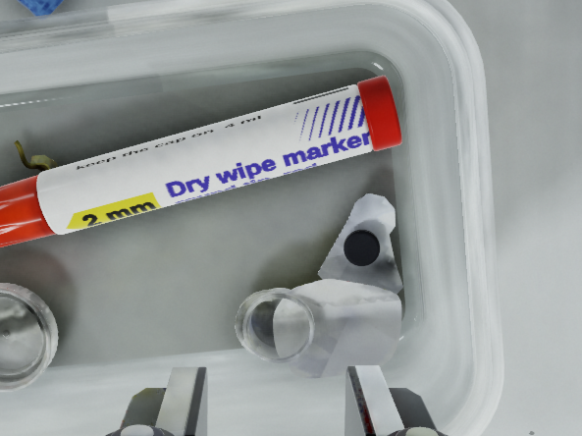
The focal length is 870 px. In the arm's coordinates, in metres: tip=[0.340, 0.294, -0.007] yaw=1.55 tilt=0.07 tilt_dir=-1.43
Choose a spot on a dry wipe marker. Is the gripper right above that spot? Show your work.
Dry wipe marker: pixel (196, 167)
Spot straight below the gripper: (291, 305)
Error right in the image ~ -0.026 m
Error up in the image ~ 0.039 m
Image right, in the arm's axes = (cos(yaw), sin(yaw)) = (cos(1.55), sin(1.55)) = (0.021, 1.000)
Image up, in the arm's axes = (-sin(yaw), cos(yaw)) = (-1.000, 0.021)
Move = error right * image right + error up * image up = -0.026 * (0.021, 1.000) + 0.039 * (-1.000, 0.021) = (-0.040, -0.025) m
Goal = tip + move = (0.340, 0.294) + (-0.040, -0.025) = (0.300, 0.269) m
Length of the move = sqrt((-0.040)**2 + (-0.025)**2) = 0.047 m
Lined up (within 0.02 m)? 0.047 >= 0.02, so no
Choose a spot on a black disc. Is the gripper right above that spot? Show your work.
Black disc: pixel (363, 245)
Spot straight below the gripper: (291, 305)
Error right in the image ~ 0.020 m
Error up in the image ~ 0.017 m
Image right, in the arm's axes = (cos(yaw), sin(yaw)) = (cos(1.55), sin(1.55)) = (0.021, 1.000)
Image up, in the arm's axes = (-sin(yaw), cos(yaw)) = (-1.000, 0.021)
Move = error right * image right + error up * image up = 0.020 * (0.021, 1.000) + 0.017 * (-1.000, 0.021) = (-0.017, 0.020) m
Goal = tip + move = (0.340, 0.294) + (-0.017, 0.020) = (0.323, 0.314) m
Length of the move = sqrt((-0.017)**2 + 0.020**2) = 0.026 m
Lined up (within 0.02 m)? 0.026 >= 0.02, so no
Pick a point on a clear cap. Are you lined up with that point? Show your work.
Clear cap: pixel (4, 348)
Spot straight below the gripper: (291, 305)
Error right in the image ~ -0.088 m
Error up in the image ~ -0.017 m
Image right, in the arm's axes = (cos(yaw), sin(yaw)) = (cos(1.55), sin(1.55)) = (0.021, 1.000)
Image up, in the arm's axes = (-sin(yaw), cos(yaw)) = (-1.000, 0.021)
Move = error right * image right + error up * image up = -0.088 * (0.021, 1.000) + (-0.017) * (-1.000, 0.021) = (0.015, -0.088) m
Goal = tip + move = (0.340, 0.294) + (0.015, -0.088) = (0.355, 0.206) m
Length of the move = sqrt(0.015**2 + (-0.088)**2) = 0.089 m
Lined up (within 0.02 m)? 0.089 >= 0.02, so no
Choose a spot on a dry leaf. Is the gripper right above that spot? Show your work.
Dry leaf: pixel (40, 159)
Spot straight below the gripper: (291, 305)
Error right in the image ~ -0.073 m
Error up in the image ~ 0.039 m
Image right, in the arm's axes = (cos(yaw), sin(yaw)) = (cos(1.55), sin(1.55)) = (0.021, 1.000)
Image up, in the arm's axes = (-sin(yaw), cos(yaw)) = (-1.000, 0.021)
Move = error right * image right + error up * image up = -0.073 * (0.021, 1.000) + 0.039 * (-1.000, 0.021) = (-0.041, -0.072) m
Goal = tip + move = (0.340, 0.294) + (-0.041, -0.072) = (0.299, 0.222) m
Length of the move = sqrt((-0.041)**2 + (-0.072)**2) = 0.083 m
Lined up (within 0.02 m)? 0.083 >= 0.02, so no
